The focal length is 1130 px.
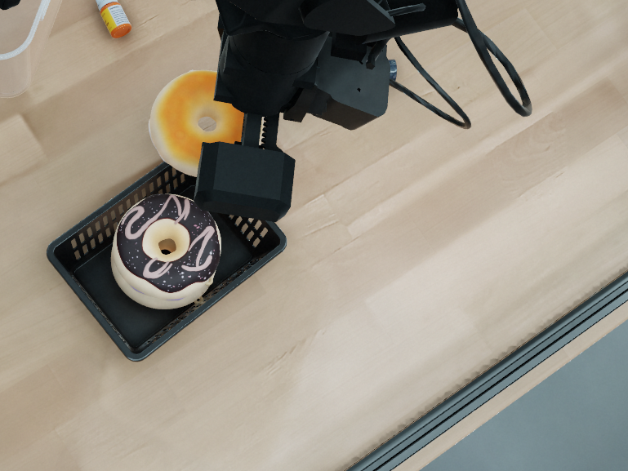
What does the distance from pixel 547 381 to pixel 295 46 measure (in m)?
1.338

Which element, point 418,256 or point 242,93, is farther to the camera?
point 418,256

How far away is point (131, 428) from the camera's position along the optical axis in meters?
0.856

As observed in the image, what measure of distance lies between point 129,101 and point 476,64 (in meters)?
0.309

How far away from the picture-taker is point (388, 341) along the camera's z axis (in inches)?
36.07

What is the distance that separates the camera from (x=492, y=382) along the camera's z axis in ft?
2.981

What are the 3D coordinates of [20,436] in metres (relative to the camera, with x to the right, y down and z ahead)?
(-0.220, 0.151, 0.838)

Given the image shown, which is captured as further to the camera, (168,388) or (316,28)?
(168,388)

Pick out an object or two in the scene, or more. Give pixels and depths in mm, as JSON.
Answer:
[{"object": "chocolate donut", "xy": [140, 225], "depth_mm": 834}]

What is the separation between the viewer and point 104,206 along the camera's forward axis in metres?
0.845

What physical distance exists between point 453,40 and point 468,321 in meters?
0.255

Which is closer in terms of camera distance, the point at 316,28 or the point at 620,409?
the point at 316,28

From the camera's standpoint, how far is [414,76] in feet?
3.245

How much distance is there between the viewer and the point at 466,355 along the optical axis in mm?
926

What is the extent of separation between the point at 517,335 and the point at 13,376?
1.337 ft

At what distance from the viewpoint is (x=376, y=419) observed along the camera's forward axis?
0.896m

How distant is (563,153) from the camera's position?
0.996m

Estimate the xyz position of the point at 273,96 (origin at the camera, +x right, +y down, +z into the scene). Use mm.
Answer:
(-26, -88, 716)
